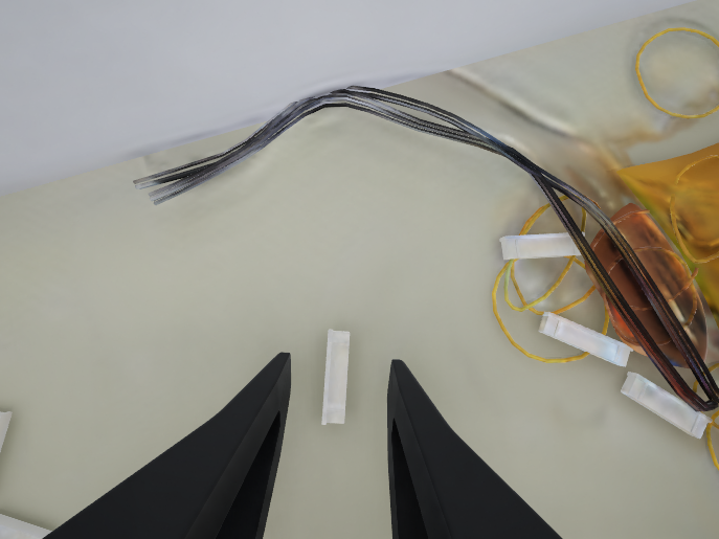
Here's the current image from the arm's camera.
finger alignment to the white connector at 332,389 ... Left 0.4 centimetres / down 2.2 centimetres.
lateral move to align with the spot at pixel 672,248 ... Right 12.4 centimetres.
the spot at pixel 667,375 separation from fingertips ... 11.0 centimetres.
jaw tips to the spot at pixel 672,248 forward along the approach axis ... 5.1 centimetres.
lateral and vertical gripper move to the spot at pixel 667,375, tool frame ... Right 10.8 centimetres / down 1.5 centimetres.
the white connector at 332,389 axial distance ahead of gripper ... 1.4 centimetres.
